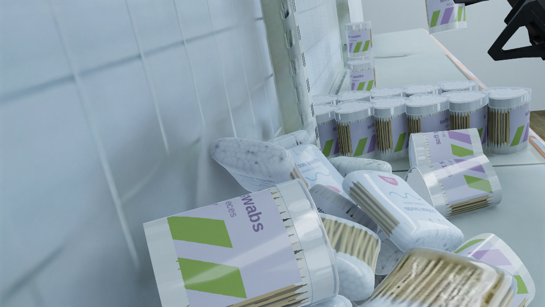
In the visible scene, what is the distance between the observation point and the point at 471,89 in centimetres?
63.6

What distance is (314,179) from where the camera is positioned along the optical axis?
0.40 meters

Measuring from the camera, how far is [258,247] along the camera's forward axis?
7.61 inches

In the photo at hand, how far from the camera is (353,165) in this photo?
0.42 meters

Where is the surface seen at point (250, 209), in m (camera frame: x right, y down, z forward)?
(-0.010, 0.025, 0.202)

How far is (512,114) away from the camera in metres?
0.56

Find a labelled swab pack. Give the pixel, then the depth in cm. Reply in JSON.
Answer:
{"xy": [373, 187], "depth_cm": 32.3}

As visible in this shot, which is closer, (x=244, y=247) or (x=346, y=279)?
(x=244, y=247)

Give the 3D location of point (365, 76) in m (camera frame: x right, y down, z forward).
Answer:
(0.202, -0.167, 0.978)

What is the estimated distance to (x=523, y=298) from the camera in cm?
29.7

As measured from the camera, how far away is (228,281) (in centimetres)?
18.6

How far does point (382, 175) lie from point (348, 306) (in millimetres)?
152

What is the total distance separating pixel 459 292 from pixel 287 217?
0.347 feet

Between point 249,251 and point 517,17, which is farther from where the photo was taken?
point 517,17

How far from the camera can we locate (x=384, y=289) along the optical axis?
24.9 cm

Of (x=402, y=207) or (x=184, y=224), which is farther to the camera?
(x=402, y=207)

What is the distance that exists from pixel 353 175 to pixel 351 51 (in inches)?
30.94

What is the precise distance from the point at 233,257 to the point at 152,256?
0.110ft
